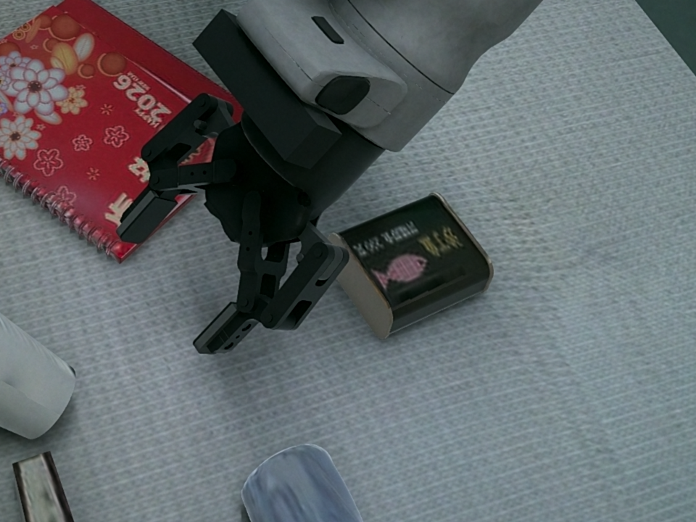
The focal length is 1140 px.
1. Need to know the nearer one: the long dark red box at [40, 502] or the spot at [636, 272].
long dark red box at [40, 502]
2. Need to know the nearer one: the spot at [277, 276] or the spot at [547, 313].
spot at [277, 276]
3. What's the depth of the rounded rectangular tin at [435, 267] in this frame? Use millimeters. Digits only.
814
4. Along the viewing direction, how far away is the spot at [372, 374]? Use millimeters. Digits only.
804
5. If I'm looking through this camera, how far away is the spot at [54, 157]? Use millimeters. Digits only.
855
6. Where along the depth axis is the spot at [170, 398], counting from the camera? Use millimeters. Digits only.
770
